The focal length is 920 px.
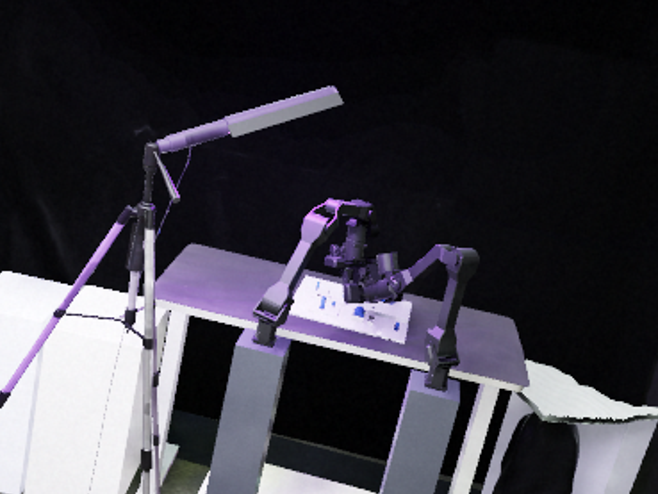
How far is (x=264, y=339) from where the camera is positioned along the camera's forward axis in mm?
2602

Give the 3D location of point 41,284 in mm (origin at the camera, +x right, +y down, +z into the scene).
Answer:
(-1005, 131, 3204)

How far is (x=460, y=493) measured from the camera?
3.140 m

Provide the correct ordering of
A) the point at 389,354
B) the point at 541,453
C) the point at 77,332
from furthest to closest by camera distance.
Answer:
the point at 541,453 → the point at 77,332 → the point at 389,354

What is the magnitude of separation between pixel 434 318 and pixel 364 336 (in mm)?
382

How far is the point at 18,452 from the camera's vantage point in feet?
10.036

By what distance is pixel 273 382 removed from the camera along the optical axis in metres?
2.591

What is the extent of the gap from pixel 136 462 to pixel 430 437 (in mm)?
1283

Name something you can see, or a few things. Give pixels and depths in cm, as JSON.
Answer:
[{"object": "light stand", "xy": [139, 259], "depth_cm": 251.8}]

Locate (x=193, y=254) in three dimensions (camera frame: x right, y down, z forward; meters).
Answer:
(-0.476, 0.025, 3.224)

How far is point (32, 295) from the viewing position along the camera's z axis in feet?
10.172

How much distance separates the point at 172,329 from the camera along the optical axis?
3.063m

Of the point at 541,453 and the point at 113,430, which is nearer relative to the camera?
the point at 113,430

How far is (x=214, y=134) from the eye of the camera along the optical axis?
2.500m

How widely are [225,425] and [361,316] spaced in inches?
22.26

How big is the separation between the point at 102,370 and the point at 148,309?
0.615 meters

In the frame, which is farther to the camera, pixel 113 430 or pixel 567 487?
pixel 567 487

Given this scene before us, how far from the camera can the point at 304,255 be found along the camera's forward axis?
2.633 meters
